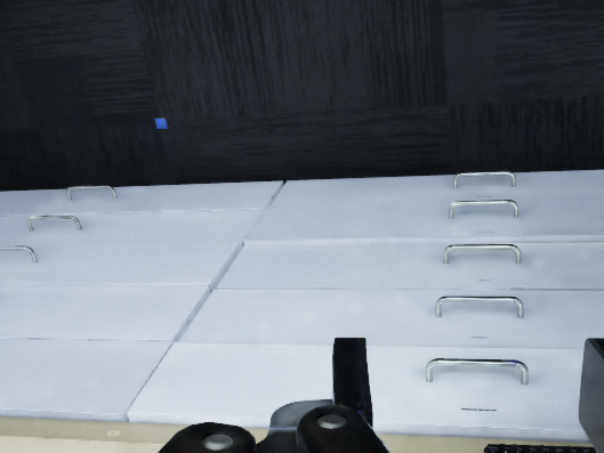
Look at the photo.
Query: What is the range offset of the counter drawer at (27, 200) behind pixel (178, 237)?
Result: 27 cm
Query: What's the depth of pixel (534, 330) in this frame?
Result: 86 cm
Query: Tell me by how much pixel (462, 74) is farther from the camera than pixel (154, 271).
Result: 25 cm
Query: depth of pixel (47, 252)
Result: 124 cm
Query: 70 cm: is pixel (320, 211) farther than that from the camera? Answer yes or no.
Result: yes
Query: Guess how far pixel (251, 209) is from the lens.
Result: 132 cm
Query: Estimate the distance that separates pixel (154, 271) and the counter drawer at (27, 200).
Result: 54 cm
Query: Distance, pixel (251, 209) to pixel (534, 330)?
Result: 61 cm
